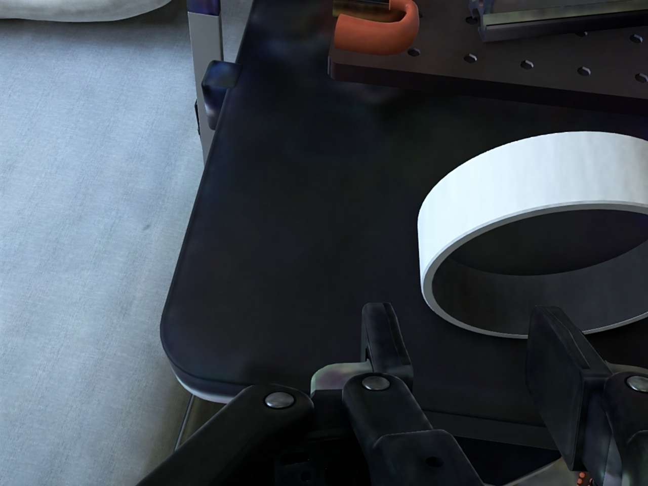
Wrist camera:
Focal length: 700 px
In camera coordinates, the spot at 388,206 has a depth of 28.4 cm.
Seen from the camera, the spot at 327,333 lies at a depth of 25.3 cm.
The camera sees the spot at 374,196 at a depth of 28.6 cm.
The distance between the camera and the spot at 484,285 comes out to 25.8 cm.
